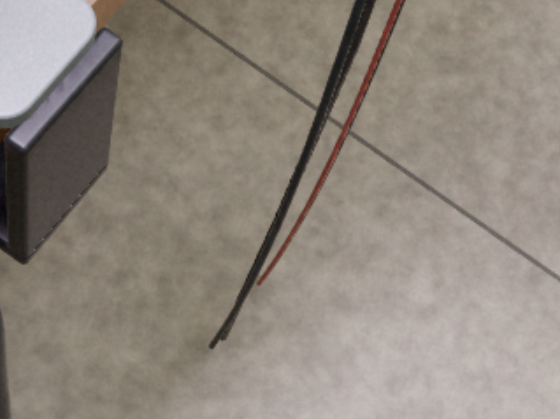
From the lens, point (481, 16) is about 1.4 metres away.
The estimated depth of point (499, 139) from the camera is 1.3 metres.
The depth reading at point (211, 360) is 1.2 metres.
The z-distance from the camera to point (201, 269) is 1.2 metres.
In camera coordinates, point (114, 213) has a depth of 1.2 metres.
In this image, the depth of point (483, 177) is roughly 1.3 metres.
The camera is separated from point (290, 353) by 1.2 metres.
